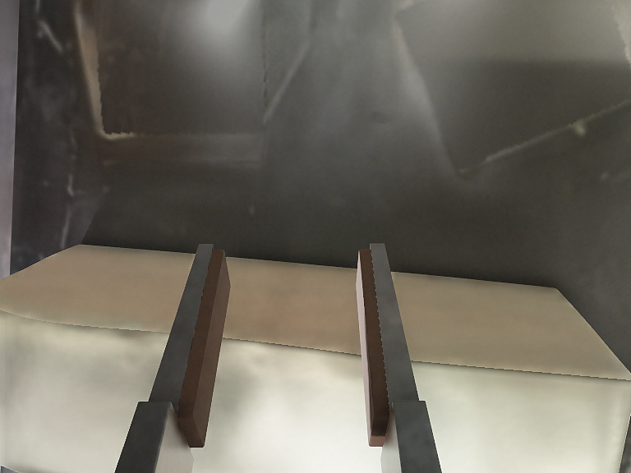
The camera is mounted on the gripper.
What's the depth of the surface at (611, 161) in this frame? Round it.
22cm.
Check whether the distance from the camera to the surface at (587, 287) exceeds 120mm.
Yes.
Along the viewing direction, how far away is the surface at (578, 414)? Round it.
15cm.
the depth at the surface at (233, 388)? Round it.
17cm.
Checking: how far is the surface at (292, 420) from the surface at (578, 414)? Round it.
9cm.
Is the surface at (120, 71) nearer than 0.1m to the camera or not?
No.
